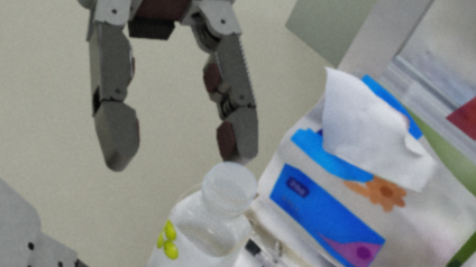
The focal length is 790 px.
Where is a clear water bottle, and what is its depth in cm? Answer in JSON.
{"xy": [195, 238], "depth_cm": 62.7}
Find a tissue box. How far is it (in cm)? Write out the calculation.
Location: (327, 181)
Edge pixels: (297, 122), (450, 259)
Size in pixels = √((450 - 297)² + (259 - 122)²) = 205 px
Real size ≈ 19.5 cm
Distance = focal length × real size / size in pixels = 790 × 19.5 / 205 = 75.1 cm
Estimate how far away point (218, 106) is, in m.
0.754
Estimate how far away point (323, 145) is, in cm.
76.4
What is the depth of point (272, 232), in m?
0.833
